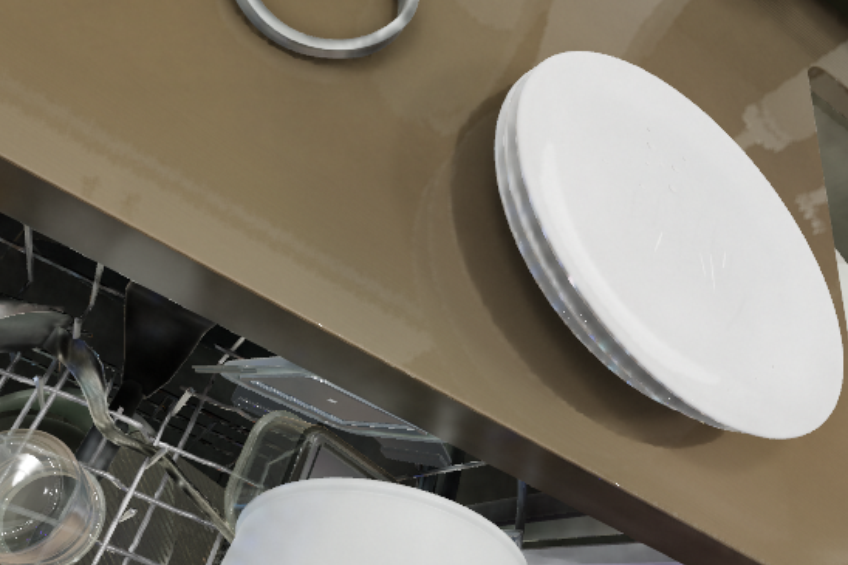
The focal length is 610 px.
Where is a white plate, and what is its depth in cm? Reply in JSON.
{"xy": [672, 180], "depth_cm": 31.2}
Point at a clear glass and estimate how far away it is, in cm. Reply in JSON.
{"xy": [17, 511], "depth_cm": 29.6}
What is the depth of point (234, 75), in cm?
25.0
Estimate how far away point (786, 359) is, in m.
0.277
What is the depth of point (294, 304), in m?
0.220
